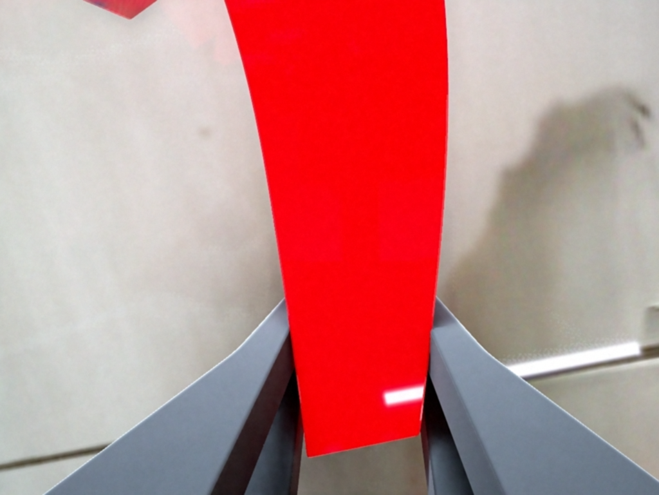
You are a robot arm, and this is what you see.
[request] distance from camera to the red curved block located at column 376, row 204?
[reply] roughly 3.4 in
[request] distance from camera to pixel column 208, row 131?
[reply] roughly 5.8 in
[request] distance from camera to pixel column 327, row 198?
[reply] roughly 3.4 in
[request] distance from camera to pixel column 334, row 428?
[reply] roughly 3.8 in
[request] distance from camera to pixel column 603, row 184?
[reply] roughly 5.7 in
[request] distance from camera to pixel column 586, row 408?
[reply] roughly 6.4 in
